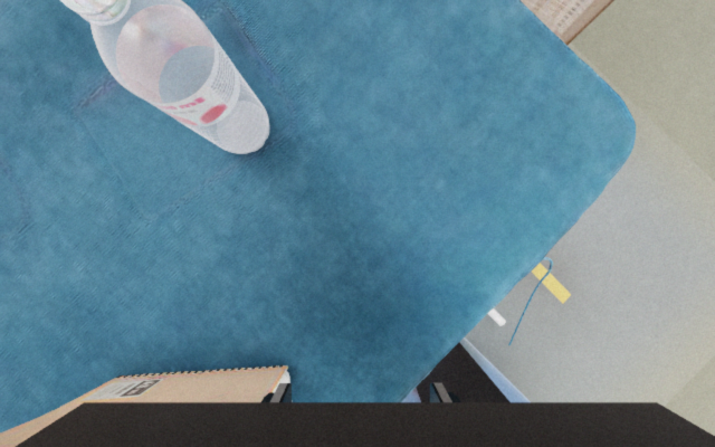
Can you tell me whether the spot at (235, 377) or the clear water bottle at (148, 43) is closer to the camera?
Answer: clear water bottle at (148, 43)
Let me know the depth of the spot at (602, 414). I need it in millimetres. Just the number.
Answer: 43
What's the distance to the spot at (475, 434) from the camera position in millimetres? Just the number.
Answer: 39
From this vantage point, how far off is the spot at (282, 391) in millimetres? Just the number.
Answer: 169
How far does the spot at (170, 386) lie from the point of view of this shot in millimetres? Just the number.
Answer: 315
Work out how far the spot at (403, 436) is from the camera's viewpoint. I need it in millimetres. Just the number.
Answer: 39
